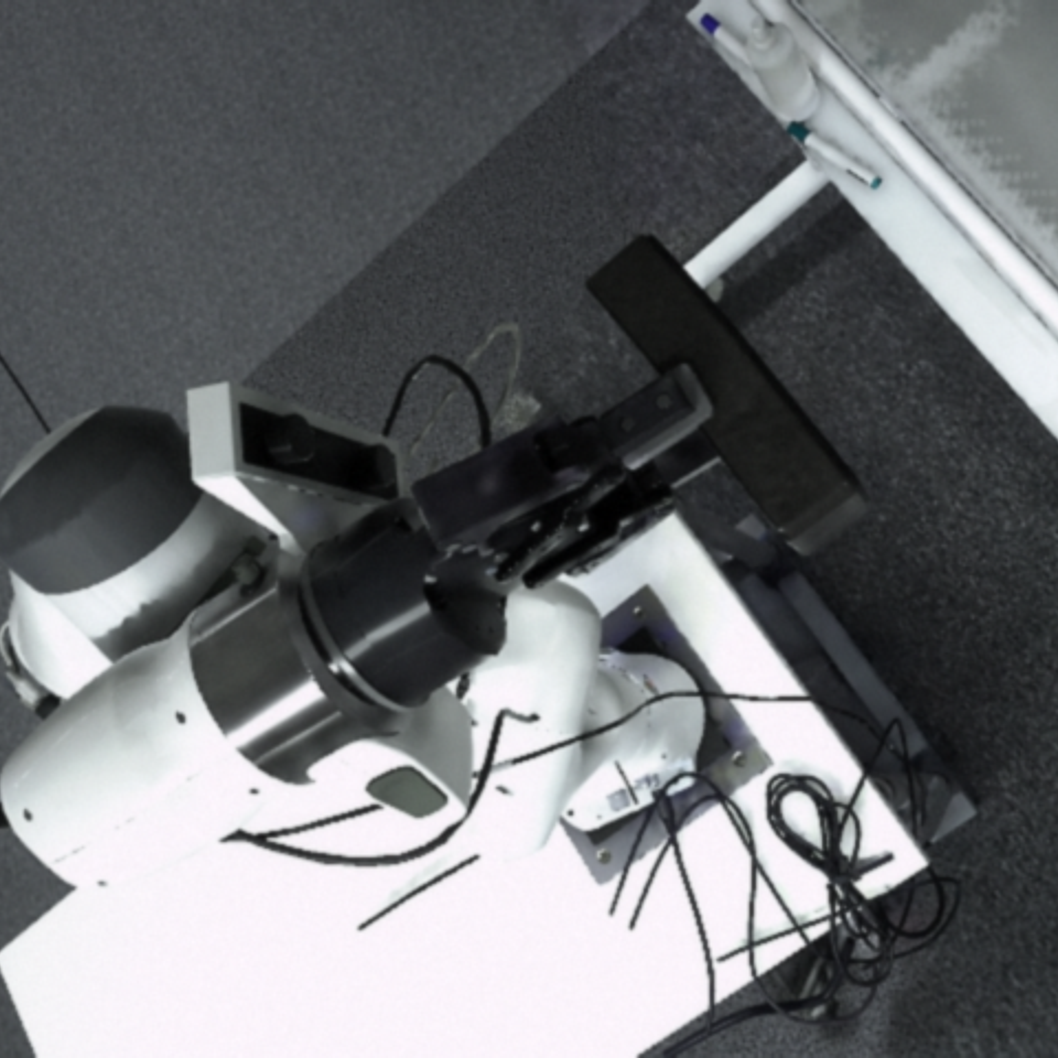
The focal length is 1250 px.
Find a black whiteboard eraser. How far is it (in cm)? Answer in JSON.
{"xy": [677, 322], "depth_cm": 43.9}
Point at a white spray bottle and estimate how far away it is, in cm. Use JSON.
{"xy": [776, 73], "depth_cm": 132.9}
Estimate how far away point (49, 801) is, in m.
0.508
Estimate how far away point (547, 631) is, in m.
1.088
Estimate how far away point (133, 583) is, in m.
0.550
